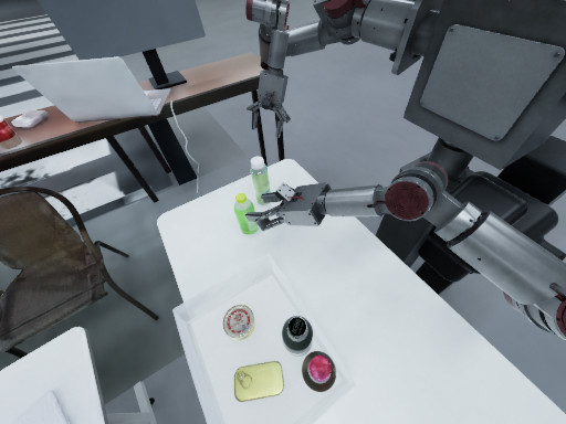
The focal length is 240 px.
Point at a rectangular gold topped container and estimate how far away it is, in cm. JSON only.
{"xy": [257, 388], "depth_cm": 47.4}
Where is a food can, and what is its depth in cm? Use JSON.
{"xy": [244, 317], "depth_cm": 57.8}
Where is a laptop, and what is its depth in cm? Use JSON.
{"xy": [83, 98], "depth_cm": 90.1}
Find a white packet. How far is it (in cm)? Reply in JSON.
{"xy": [31, 119], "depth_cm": 100.4}
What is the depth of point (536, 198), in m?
0.714
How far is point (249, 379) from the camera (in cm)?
48.4
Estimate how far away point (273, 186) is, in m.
0.904
